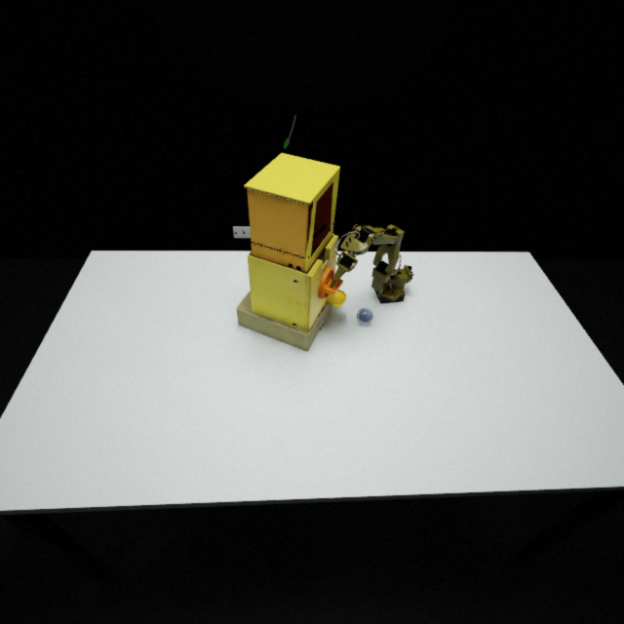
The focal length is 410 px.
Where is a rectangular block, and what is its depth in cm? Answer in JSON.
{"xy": [257, 325], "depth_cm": 119.0}
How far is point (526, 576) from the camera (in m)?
1.453
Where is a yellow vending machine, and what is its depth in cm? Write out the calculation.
Pixel: (297, 261)
Edges: (290, 155), (299, 328)
Apparent span = sqrt((299 - 290)^2 + (328 - 155)^2) = 173 px
Real span ≈ 44.9 cm
Distance = focal length * real span / apparent span = 410 * 44.9 / 173 = 106.4 cm
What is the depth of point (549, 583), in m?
1.441
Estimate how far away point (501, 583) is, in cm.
143.5
